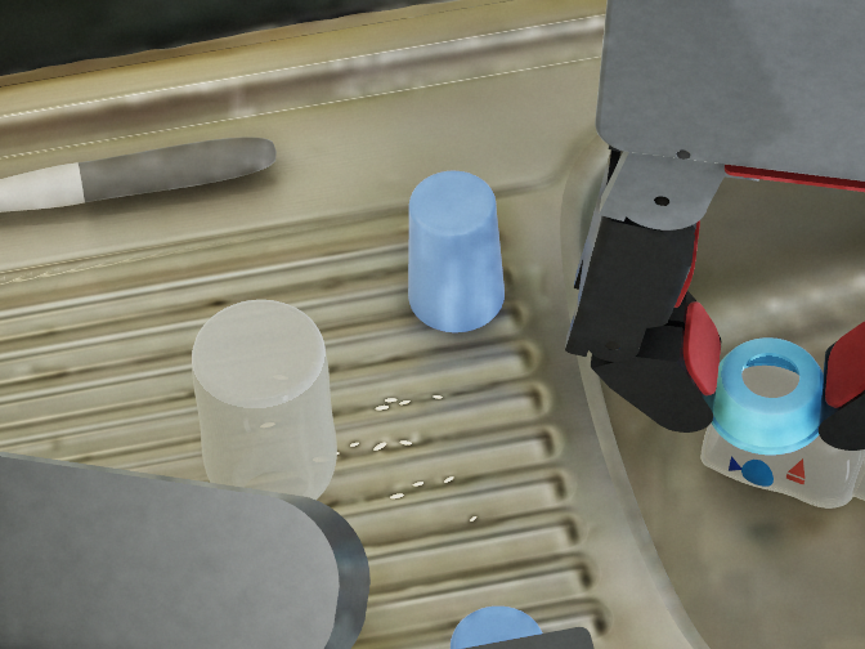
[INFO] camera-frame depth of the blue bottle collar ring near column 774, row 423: 1.48 m
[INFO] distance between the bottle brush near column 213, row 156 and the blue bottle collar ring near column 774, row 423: 0.30 m
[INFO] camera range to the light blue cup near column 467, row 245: 1.55 m
